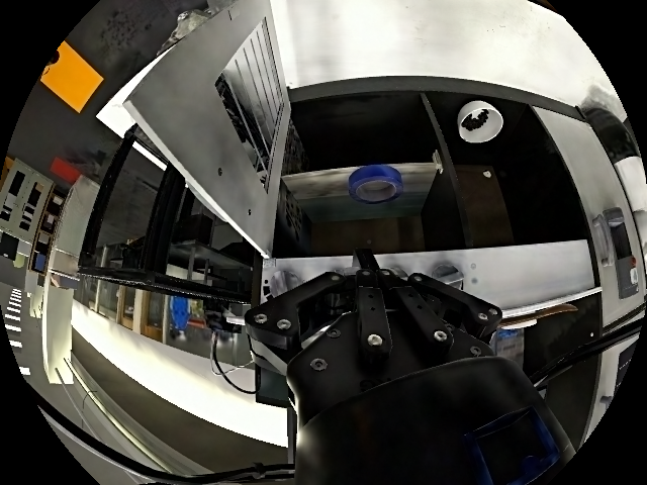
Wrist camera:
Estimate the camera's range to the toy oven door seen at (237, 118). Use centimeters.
That's 19 centimeters.
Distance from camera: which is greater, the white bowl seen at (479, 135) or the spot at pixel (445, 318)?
The farther one is the white bowl seen at (479, 135).
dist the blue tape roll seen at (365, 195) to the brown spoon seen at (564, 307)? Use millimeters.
Around 415 millimeters, point to point.
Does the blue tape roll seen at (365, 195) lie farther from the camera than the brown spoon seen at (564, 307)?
Yes
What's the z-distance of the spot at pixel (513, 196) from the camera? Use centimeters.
47 centimeters.
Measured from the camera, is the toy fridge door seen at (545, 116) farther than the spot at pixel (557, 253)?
Yes
